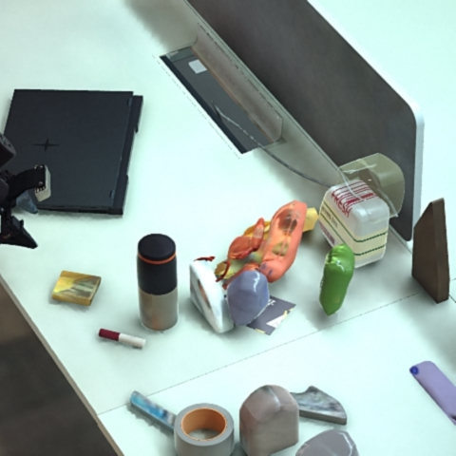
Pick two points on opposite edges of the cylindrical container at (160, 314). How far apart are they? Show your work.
Physical size ≈ 7.1 cm
Opposite edges: (137, 283), (177, 281)
Apparent size = √((177 − 137)² + (283 − 281)²) = 40 px
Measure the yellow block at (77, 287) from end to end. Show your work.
Physical size ≈ 7.8 cm
Opposite edges: (56, 284), (96, 291)
Apparent size = √((96 − 56)² + (291 − 284)²) = 41 px
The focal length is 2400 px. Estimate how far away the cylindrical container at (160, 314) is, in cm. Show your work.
Distance from the camera = focal length × physical size / apparent size = 2400 × 7.1 / 40 = 426.0 cm
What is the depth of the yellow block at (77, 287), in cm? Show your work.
Distance from the camera = focal length × physical size / apparent size = 2400 × 7.8 / 41 = 456.6 cm
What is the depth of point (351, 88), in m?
4.446
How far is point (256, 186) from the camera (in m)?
4.614
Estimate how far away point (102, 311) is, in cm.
436.3
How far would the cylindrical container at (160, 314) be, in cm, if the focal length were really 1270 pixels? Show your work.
Distance from the camera = focal length × physical size / apparent size = 1270 × 7.1 / 40 = 225.4 cm
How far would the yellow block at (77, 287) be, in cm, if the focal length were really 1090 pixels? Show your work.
Distance from the camera = focal length × physical size / apparent size = 1090 × 7.8 / 41 = 207.4 cm
